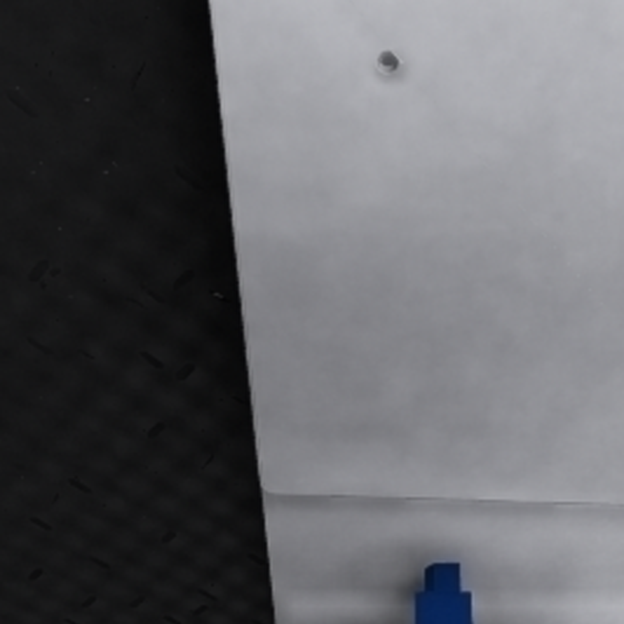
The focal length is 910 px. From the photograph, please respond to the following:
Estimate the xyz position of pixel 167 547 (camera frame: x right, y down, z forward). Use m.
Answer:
(-0.034, 0.055, 0.212)

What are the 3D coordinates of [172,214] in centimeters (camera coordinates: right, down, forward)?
(-2.3, -1.6, 16.3)

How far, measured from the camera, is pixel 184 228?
16.4 cm

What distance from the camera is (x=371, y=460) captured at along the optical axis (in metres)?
0.164

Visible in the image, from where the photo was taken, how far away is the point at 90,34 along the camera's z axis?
14.8 cm

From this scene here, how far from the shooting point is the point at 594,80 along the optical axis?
0.122 metres

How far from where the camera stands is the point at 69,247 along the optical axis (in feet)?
0.553

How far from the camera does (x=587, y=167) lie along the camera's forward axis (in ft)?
0.423

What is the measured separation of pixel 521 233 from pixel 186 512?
0.107 meters

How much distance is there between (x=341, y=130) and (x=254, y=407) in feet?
0.172

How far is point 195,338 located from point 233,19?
6.9 centimetres

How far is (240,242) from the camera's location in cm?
14.2

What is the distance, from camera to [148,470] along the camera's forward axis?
0.198 meters

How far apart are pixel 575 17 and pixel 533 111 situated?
0.042ft

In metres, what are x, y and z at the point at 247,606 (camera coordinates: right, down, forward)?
(-0.016, 0.073, 0.222)

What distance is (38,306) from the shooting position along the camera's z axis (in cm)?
17.6

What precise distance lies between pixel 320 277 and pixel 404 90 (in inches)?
1.25
